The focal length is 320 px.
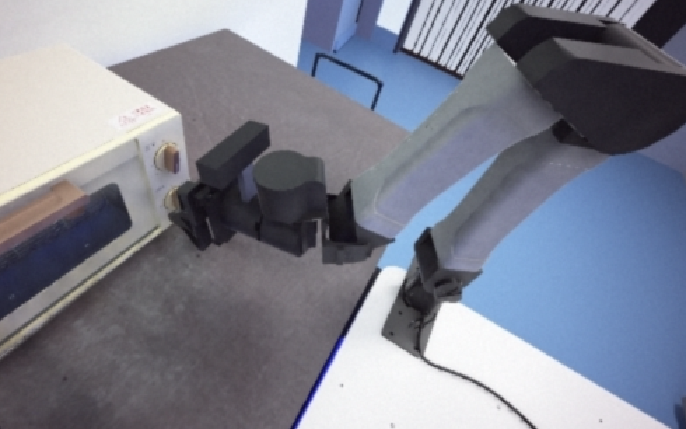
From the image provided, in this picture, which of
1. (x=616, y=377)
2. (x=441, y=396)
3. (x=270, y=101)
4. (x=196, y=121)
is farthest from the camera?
(x=616, y=377)

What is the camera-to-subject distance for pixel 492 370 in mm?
500

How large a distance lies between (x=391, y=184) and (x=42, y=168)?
322 mm

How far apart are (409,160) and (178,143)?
29.1 cm

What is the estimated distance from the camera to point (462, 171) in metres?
0.299

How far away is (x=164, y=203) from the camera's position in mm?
434

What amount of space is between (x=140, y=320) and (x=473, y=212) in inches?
17.15

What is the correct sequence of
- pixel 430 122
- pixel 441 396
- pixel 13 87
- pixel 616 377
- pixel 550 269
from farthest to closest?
pixel 550 269, pixel 616 377, pixel 441 396, pixel 13 87, pixel 430 122

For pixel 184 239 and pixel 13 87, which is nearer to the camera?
pixel 13 87

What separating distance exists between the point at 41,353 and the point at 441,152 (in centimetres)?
49.3

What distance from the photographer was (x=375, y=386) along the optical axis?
17.13 inches

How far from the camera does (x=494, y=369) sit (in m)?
0.503

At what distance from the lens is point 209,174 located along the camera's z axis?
0.987ft

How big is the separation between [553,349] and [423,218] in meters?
0.836

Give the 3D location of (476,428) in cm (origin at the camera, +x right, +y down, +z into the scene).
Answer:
(17.9, 29.0, 43.8)

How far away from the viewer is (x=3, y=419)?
300 mm

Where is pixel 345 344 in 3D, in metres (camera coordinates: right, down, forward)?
(0.001, 0.189, 0.461)

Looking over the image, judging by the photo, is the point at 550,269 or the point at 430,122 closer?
the point at 430,122

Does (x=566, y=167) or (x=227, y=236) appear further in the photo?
(x=227, y=236)

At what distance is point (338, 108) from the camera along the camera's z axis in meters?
0.859

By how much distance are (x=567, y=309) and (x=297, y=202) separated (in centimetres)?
185.1

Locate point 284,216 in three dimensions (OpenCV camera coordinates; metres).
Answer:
(-0.060, 0.003, 0.320)

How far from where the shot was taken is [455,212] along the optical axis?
15.82 inches
